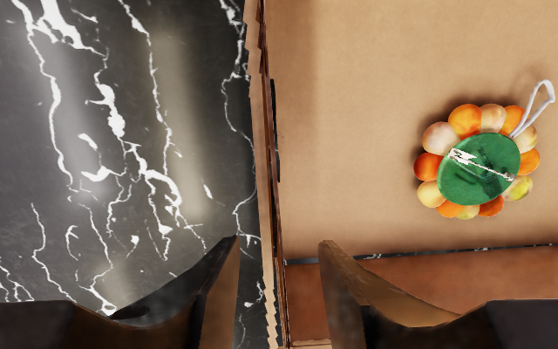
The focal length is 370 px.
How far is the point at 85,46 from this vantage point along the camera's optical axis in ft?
0.57

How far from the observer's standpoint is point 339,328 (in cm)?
11.0

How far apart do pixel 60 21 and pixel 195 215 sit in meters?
0.12

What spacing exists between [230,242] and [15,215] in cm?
16.4

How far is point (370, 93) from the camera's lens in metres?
0.19

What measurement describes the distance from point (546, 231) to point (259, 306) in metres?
0.20

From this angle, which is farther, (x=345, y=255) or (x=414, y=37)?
(x=414, y=37)

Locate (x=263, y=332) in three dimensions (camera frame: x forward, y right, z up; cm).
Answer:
(27.5, -1.1, -11.9)

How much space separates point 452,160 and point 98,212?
0.664 feet

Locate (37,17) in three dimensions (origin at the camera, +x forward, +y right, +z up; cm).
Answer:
(16.8, -11.1, 7.2)

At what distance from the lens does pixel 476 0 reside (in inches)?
6.59

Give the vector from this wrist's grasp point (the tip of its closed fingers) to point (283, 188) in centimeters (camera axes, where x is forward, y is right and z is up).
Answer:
(6.8, 0.3, 1.6)

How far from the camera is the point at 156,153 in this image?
203 mm

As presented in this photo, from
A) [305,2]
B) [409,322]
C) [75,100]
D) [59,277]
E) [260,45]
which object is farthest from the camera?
[59,277]

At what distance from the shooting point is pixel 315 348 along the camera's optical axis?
186 millimetres

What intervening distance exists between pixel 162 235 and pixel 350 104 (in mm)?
138

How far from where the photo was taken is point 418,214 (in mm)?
225

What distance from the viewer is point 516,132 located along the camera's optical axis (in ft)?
0.61

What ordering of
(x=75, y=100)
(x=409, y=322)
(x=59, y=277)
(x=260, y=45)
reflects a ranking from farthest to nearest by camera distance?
(x=59, y=277)
(x=75, y=100)
(x=260, y=45)
(x=409, y=322)

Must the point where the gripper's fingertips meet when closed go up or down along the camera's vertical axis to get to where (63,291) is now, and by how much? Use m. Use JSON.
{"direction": "down", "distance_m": 0.056}

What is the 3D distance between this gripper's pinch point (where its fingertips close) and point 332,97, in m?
0.08

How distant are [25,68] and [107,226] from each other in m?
0.10

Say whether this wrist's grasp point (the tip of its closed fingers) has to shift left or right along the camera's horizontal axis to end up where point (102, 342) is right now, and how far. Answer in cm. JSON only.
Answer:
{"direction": "left", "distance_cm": 2.0}

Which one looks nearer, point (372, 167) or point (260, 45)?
point (260, 45)

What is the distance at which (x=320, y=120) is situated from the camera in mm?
192

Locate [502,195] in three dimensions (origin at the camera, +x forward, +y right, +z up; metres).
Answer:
(0.207, 0.126, -0.012)

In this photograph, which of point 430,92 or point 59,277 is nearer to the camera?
point 430,92
